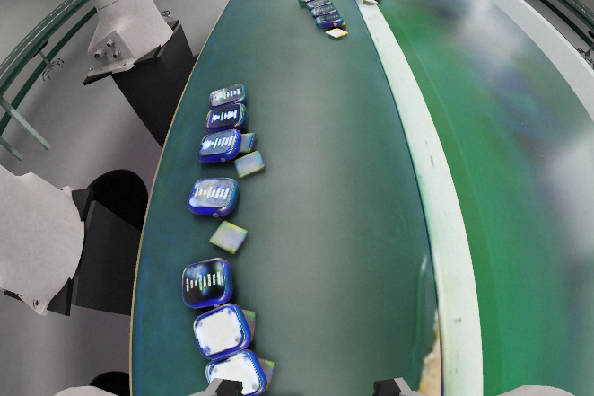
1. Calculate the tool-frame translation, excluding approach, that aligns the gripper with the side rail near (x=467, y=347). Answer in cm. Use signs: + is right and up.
14.6, -2.1
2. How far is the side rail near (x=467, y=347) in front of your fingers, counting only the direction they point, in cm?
8.0
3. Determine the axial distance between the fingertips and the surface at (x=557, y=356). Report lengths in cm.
6.5
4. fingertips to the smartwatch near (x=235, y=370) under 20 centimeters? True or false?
true
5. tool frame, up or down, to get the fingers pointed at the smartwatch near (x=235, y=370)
down
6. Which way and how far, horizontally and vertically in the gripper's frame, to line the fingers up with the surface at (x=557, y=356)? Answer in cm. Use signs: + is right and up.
28.0, -6.0
